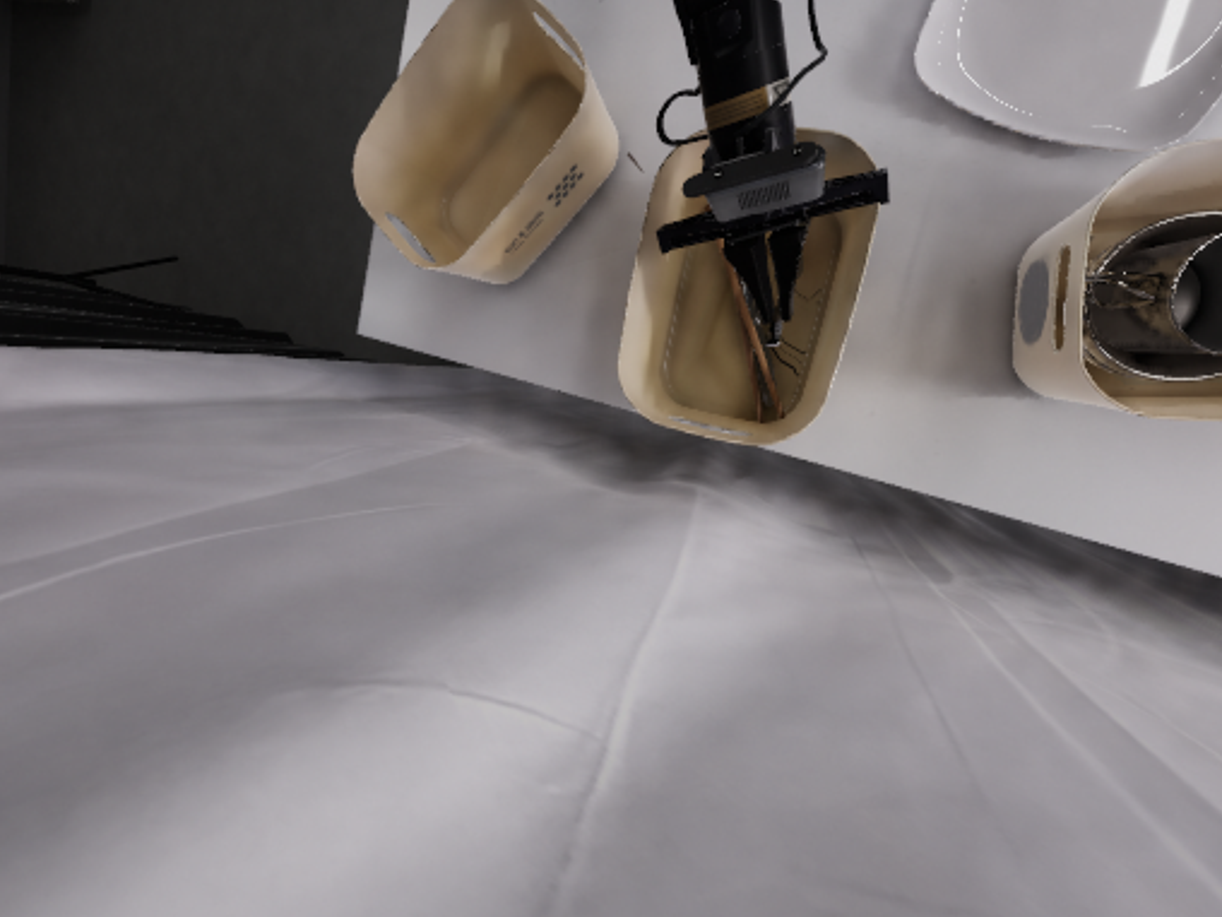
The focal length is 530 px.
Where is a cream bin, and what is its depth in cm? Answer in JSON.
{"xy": [523, 155], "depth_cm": 63.1}
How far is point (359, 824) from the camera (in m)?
0.14
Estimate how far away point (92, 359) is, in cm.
47.4
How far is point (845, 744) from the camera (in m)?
0.23
